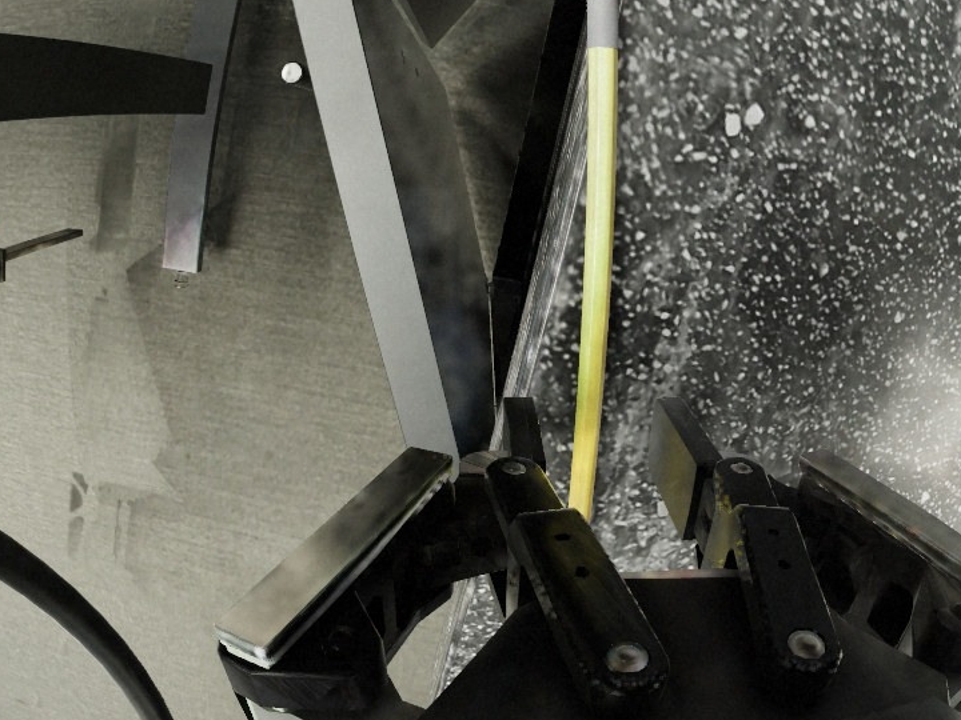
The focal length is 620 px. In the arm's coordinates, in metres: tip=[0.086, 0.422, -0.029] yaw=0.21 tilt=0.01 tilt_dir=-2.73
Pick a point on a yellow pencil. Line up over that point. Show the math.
Yellow pencil: pixel (601, 110)
Going straight down, the gripper lands at: (588, 419)
Error right in the image ≈ 0.000 m
Error up in the image ≈ 0.085 m
Image right, in the arm's axes = (cos(yaw), sin(yaw)) = (cos(0.21), sin(0.21)) = (0.978, 0.208)
Image up, in the arm's axes = (-sin(yaw), cos(yaw)) = (-0.208, 0.978)
Move = error right * image right + error up * image up = 0.000 * (0.978, 0.208) + 0.085 * (-0.208, 0.978) = (-0.018, 0.083) m
Target = tip + move = (0.086, 0.422) + (-0.018, 0.083) = (0.068, 0.505) m
Length of the move = sqrt((-0.018)^2 + 0.083^2) = 0.085 m
Lined up to begin with (within 0.02 m)? 0.085 >= 0.02, so no
